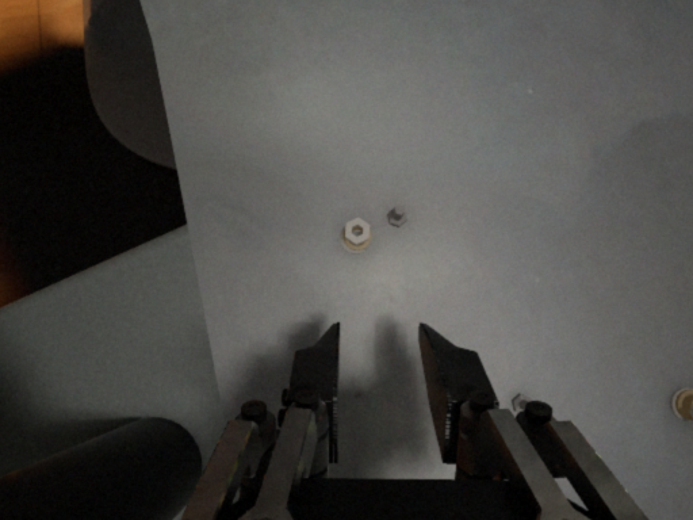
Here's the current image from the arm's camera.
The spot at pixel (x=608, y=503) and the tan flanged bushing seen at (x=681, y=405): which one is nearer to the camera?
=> spot at pixel (x=608, y=503)
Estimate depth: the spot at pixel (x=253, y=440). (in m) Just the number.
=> 0.124
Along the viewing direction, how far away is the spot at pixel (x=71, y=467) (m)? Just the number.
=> 0.484
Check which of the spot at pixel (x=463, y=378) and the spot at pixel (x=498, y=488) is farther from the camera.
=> spot at pixel (x=463, y=378)
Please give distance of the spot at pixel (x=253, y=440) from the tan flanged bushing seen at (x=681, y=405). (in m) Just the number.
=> 0.232
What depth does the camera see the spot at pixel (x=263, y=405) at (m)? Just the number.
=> 0.135
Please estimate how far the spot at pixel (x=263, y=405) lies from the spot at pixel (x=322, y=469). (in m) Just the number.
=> 0.024
